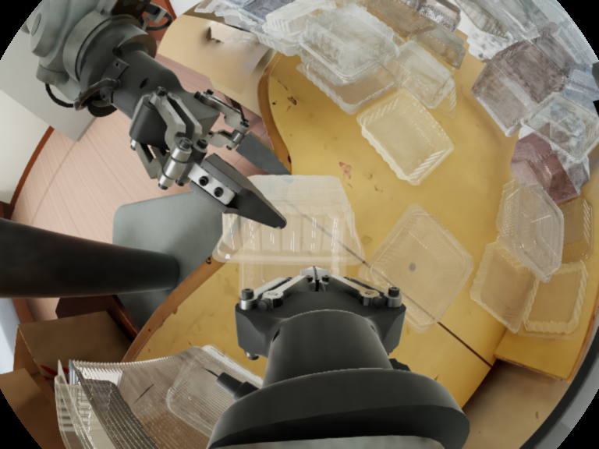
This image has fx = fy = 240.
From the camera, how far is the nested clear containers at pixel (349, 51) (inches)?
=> 8.2in
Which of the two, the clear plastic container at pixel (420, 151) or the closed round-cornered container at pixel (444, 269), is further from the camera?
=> the clear plastic container
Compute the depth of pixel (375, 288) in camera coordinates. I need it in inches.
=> 5.0in
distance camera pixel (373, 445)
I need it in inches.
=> 0.9in
